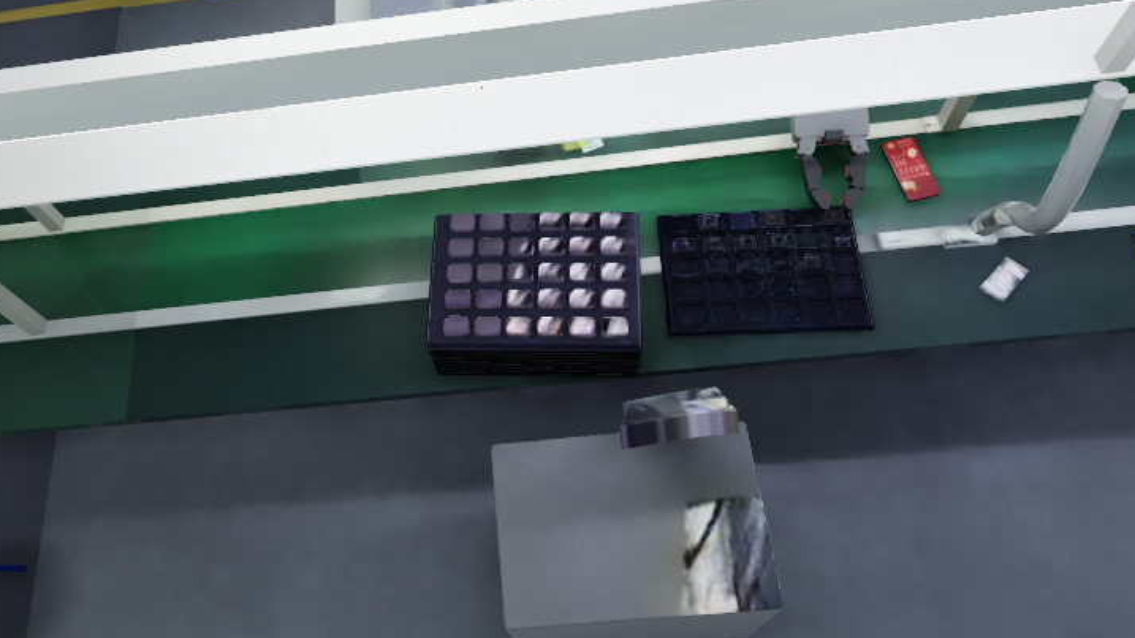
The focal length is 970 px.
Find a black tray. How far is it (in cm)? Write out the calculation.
Location: (686, 287)
Opposite edges: (662, 278), (862, 267)
Span in pixels = √((862 - 662)² + (278 - 267)²) = 200 px
Physical span ≈ 47.0 cm
Depth = focal length · physical span / span in pixels = 970 · 47.0 / 200 = 227.9 cm
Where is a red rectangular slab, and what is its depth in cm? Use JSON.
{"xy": [917, 182], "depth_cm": 240.2}
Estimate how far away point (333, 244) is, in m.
2.574
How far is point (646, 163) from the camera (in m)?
2.544
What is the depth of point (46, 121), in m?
1.402
